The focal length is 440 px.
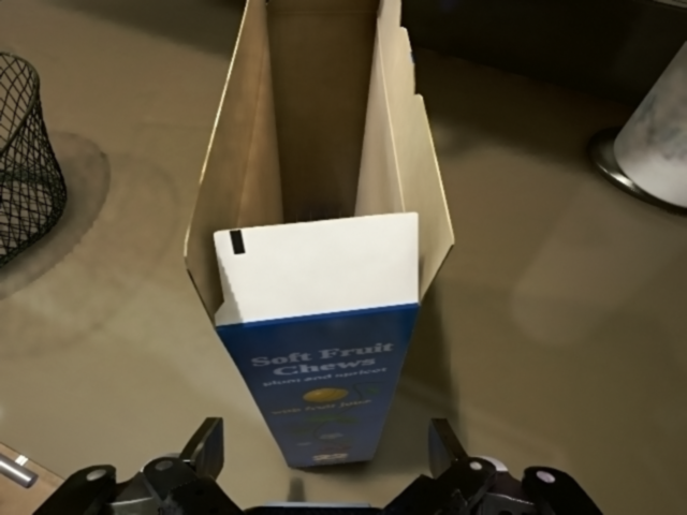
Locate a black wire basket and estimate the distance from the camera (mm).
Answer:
(30, 239), 385 mm

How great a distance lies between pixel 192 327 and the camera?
0.349 metres

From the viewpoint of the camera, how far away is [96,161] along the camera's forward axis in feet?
1.470

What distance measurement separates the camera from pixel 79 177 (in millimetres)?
434

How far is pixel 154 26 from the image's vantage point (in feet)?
1.965

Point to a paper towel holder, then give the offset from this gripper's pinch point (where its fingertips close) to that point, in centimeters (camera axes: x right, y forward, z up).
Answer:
(599, 146), offset (28.8, 28.6, 19.8)

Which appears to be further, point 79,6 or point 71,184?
point 79,6

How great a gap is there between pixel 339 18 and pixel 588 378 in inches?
12.32

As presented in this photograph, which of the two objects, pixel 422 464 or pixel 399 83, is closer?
pixel 399 83

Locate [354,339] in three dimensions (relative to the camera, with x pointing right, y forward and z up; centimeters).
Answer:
(0.3, 13.4, -2.5)

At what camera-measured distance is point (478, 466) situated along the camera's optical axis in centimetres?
13.8

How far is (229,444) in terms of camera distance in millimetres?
302

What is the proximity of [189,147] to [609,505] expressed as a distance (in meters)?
0.475

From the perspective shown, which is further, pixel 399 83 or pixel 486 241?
pixel 486 241

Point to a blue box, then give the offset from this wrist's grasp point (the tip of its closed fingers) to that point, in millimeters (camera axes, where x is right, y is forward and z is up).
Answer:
(320, 329), offset (0, -72, 55)

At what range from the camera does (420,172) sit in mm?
127

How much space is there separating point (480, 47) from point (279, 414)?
55.7 cm

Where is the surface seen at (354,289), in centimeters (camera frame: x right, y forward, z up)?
(0.3, 11.6, -0.8)

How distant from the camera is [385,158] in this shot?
183 millimetres

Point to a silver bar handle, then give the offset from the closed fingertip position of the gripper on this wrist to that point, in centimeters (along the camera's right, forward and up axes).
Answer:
(27, 480), offset (-27.0, 18.9, -11.9)

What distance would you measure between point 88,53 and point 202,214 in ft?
1.939
